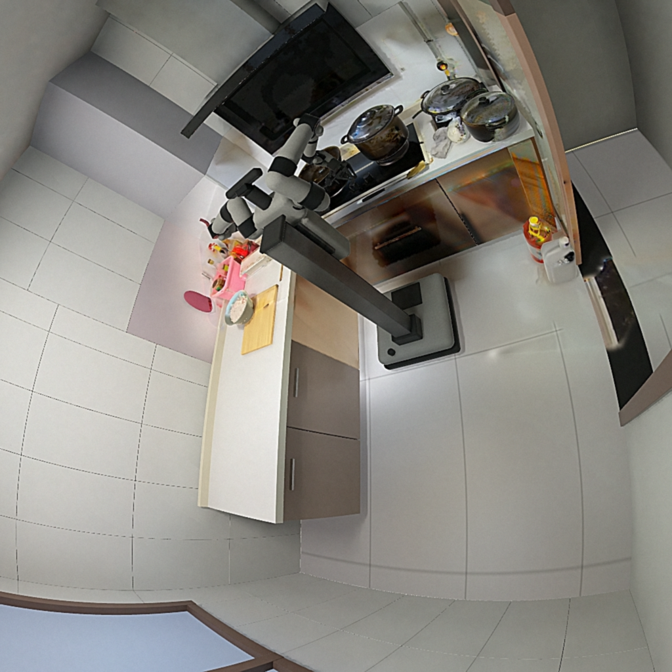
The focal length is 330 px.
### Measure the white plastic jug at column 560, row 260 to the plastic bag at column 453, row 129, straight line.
approximately 82 cm

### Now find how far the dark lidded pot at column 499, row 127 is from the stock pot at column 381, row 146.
approximately 59 cm

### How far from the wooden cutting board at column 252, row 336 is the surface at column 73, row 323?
approximately 98 cm

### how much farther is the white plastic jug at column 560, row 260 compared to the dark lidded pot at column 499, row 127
approximately 32 cm

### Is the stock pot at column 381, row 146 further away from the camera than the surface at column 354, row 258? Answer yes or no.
no

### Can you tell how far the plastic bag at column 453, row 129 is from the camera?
approximately 126 cm

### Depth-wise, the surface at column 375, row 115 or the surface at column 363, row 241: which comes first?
the surface at column 375, row 115

